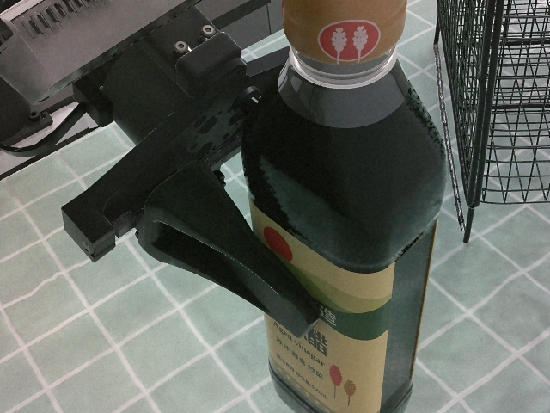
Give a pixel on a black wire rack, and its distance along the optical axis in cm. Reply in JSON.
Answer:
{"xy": [455, 86], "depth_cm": 55.0}

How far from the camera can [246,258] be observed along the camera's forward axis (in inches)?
10.85

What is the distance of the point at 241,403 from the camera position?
456 millimetres

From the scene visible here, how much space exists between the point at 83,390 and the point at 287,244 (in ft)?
0.843

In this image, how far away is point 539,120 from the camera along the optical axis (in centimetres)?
59.1

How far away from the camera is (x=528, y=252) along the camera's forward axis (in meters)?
0.508

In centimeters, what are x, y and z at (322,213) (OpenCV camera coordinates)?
(1.5, 0.2, 23.6)

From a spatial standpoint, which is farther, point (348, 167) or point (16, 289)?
point (16, 289)

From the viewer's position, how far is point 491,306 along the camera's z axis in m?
0.482

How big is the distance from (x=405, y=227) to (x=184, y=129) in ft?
0.311

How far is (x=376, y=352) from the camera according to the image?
290 mm

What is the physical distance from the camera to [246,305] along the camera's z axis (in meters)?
0.503

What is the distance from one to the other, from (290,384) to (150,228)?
0.369 ft

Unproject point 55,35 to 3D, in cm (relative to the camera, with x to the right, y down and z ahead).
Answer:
(-6.4, -4.9, 22.4)

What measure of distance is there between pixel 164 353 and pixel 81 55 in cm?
29.1

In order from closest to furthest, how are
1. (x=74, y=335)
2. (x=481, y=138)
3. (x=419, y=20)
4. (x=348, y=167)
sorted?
1. (x=348, y=167)
2. (x=481, y=138)
3. (x=74, y=335)
4. (x=419, y=20)

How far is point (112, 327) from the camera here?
501 millimetres

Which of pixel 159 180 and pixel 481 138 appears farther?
pixel 481 138
